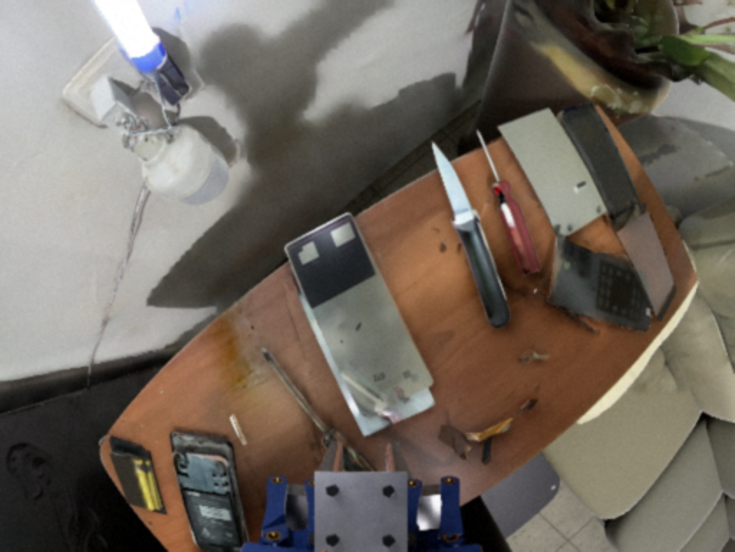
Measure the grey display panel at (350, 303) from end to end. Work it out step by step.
Actual span ≈ 15.7 cm
Opposite edges: (314, 229), (398, 401)
Span in pixels = √((398 − 314)² + (401 − 229)²) = 191 px
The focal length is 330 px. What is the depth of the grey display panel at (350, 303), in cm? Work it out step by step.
Depth = focal length × actual span ÷ span in pixels = 330 × 15.7 ÷ 191 = 27.1 cm
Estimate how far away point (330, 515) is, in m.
0.078
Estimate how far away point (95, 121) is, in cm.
20.6
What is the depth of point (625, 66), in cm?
32.2
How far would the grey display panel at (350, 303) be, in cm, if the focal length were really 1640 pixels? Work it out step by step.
Depth = focal length × actual span ÷ span in pixels = 1640 × 15.7 ÷ 191 = 134.8 cm
